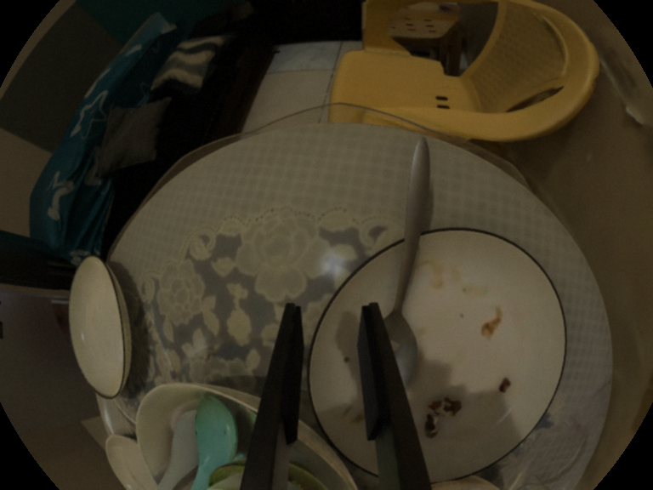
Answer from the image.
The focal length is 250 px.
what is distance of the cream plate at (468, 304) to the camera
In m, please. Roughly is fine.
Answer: 0.17 metres
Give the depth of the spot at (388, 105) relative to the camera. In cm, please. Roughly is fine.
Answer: 58 centimetres
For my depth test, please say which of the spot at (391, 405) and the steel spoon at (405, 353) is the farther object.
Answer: The steel spoon at (405, 353)
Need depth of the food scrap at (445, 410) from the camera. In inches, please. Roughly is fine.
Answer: 6 inches
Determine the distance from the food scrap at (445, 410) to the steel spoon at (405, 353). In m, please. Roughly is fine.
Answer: 0.06 metres
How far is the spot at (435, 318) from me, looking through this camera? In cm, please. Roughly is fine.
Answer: 17 centimetres
